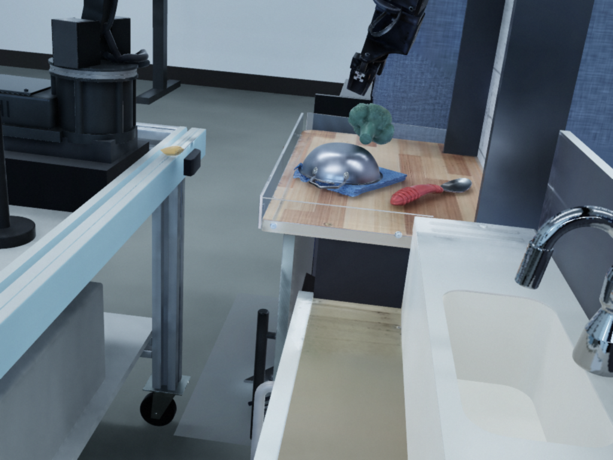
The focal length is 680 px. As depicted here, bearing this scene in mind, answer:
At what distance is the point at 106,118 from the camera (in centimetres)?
75.2

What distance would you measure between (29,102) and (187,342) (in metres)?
0.774

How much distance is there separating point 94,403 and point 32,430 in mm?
170

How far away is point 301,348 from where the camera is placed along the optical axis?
59.1cm

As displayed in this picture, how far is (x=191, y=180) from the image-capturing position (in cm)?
242.0

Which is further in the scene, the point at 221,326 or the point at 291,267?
the point at 221,326

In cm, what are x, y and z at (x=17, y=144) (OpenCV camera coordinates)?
(-32.4, -9.6, 76.3)

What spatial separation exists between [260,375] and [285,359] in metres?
0.213

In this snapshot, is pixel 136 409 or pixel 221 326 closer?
pixel 136 409

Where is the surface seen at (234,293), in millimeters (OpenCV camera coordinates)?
(-172, 152, 1641)

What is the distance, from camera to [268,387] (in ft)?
2.016

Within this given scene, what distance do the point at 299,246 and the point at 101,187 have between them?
0.735 ft

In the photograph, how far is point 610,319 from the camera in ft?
1.294

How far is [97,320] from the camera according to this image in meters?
0.888

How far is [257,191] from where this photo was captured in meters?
2.362

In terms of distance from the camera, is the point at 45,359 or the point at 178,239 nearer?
the point at 45,359

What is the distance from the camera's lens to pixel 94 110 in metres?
0.743
